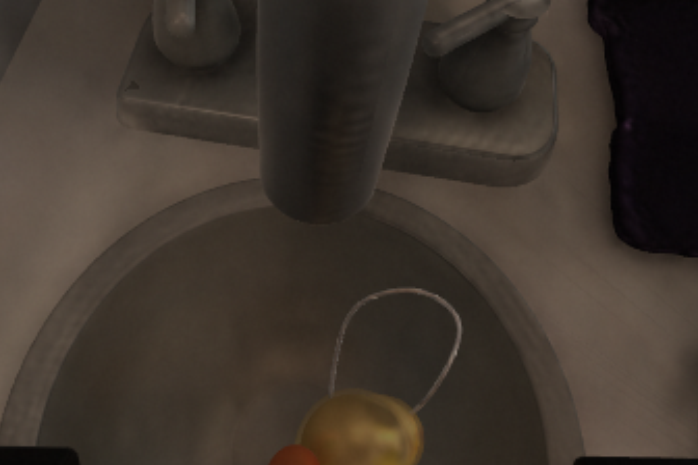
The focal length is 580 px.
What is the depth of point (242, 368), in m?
0.221
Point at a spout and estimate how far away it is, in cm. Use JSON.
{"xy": [318, 148], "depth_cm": 7.5}
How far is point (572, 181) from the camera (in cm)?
20.5
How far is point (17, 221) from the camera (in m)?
0.189
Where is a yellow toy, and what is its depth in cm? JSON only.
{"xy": [327, 463], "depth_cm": 13.1}
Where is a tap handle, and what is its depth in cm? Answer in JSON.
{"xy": [497, 71], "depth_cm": 18.0}
